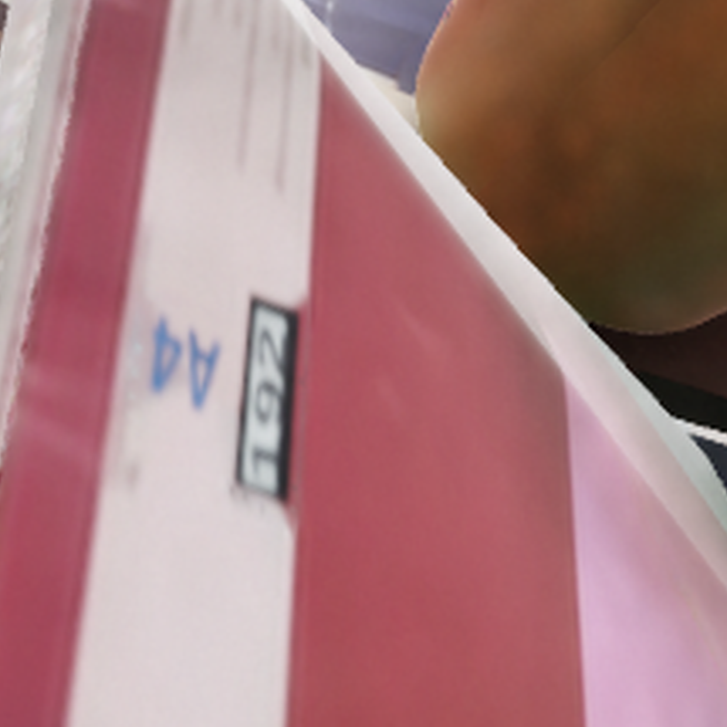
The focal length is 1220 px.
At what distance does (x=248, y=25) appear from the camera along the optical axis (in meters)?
0.185

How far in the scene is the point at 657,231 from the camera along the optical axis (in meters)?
0.320

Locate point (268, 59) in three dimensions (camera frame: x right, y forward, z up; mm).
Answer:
(-15, 186, 47)

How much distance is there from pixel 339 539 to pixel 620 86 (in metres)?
0.167

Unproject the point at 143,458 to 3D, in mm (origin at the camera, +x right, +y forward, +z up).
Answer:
(-26, 144, -11)

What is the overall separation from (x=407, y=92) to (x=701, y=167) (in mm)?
113

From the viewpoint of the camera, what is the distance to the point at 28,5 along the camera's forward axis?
16.1cm

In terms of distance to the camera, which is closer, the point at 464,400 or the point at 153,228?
the point at 153,228

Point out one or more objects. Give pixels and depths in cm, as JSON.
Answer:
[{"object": "notebook", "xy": [312, 637], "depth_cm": 15.8}, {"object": "brown plastic bucket", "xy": [634, 76], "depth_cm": 28.8}]

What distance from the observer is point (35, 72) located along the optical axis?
152mm

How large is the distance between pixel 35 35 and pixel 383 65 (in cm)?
23.3

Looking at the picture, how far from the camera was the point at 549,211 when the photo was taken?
0.332 m

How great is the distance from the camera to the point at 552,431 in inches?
8.73

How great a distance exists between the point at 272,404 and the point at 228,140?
39mm

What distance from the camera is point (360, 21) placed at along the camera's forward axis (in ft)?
1.257

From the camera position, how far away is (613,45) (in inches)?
11.34
